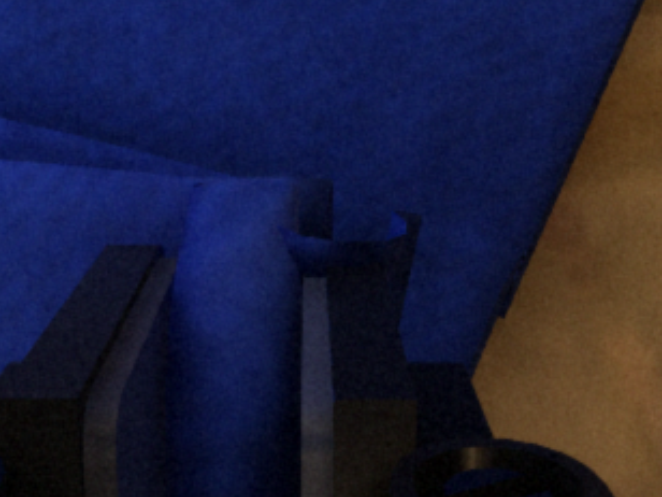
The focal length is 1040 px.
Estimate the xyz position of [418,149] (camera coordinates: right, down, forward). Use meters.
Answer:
(0.011, -0.013, 0.131)

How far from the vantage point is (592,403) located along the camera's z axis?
14.3 centimetres

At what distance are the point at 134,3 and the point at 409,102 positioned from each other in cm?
3.7

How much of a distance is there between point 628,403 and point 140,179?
0.075 metres

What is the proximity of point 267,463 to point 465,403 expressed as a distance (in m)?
0.017

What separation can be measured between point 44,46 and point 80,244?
0.035 m

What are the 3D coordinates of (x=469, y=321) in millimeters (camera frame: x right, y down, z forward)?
(18, 9, 134)

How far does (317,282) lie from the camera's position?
91 millimetres

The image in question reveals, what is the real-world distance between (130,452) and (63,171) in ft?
0.162

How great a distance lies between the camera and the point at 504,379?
0.143m

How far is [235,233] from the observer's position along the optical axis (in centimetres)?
9.2

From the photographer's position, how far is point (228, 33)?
0.425 feet

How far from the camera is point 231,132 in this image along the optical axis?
0.436 ft

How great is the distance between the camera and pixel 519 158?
13.0 centimetres

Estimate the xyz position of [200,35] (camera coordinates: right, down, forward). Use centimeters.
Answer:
(-1.6, -2.7, 13.0)

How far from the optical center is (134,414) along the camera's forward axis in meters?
0.073

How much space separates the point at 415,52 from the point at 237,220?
1.78 inches

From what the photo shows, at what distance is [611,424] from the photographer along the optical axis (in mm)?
143
